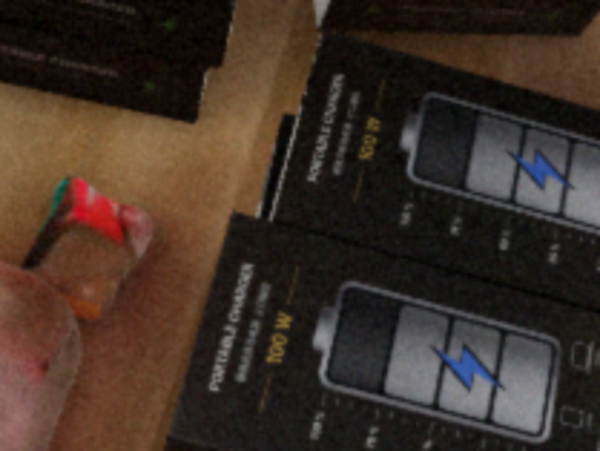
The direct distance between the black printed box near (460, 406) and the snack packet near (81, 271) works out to 309 mm.
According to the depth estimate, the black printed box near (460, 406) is 580 mm from the camera.
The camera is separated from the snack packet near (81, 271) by 826 mm.
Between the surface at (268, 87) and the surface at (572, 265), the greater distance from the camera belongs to the surface at (268, 87).
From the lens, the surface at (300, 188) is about 615 mm away.
